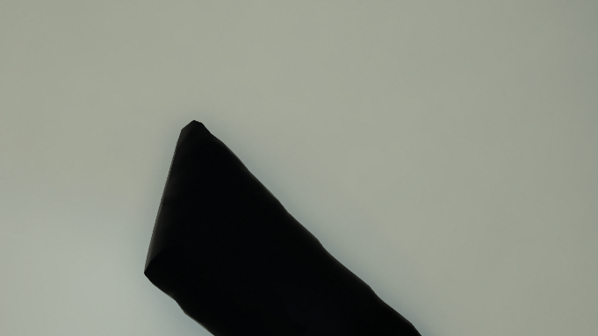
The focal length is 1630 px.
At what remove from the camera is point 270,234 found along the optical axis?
2.030 feet

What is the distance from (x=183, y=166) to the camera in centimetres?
63.4

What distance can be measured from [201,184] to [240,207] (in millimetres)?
17

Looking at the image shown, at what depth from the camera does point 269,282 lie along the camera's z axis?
0.60 metres

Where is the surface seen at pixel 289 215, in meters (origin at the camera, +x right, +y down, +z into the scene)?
(-0.004, 0.018, 0.635)

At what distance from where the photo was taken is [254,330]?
598mm

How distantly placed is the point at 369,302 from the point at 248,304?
0.172 ft

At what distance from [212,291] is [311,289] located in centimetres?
3.8

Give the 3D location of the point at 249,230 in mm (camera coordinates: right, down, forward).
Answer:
(-19, 24, 615)

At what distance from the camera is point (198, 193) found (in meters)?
0.62

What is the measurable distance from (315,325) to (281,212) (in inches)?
2.08

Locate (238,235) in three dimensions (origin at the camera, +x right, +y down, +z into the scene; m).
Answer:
(-0.023, 0.025, 0.611)

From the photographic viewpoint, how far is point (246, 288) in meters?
0.60

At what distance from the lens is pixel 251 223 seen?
0.62m

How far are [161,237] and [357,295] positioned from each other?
0.257 feet

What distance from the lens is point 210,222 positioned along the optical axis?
610 millimetres

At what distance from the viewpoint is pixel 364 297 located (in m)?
0.62
